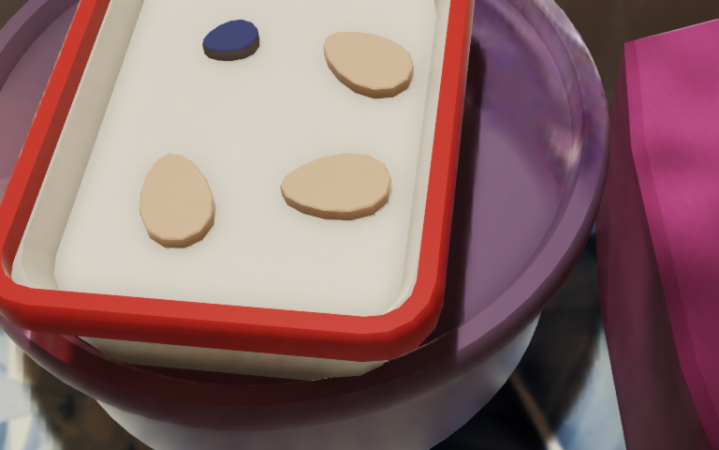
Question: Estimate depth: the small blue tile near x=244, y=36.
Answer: 285 millimetres.

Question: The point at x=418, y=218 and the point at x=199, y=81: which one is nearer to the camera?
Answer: The point at x=418, y=218.

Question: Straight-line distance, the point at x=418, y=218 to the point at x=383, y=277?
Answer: 15 millimetres.

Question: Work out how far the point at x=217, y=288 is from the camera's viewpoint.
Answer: 245 millimetres.

